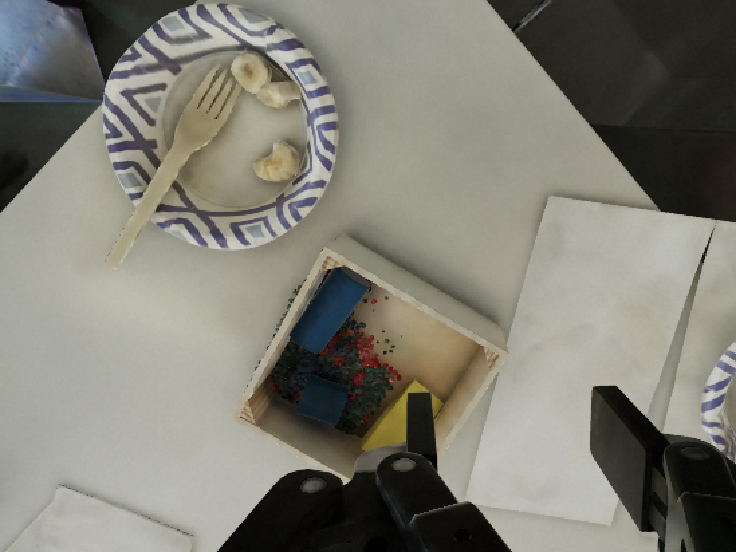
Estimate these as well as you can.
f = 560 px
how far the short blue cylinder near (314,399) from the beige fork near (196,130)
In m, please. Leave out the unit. 0.199
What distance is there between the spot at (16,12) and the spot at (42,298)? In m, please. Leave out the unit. 0.728
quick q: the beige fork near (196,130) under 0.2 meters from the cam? Nope
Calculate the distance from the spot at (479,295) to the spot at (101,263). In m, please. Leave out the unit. 0.278
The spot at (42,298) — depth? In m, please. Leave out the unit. 0.442
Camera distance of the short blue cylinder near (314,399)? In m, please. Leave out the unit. 0.394
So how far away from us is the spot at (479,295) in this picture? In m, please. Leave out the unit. 0.399
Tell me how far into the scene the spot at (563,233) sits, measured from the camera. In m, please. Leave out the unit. 0.378
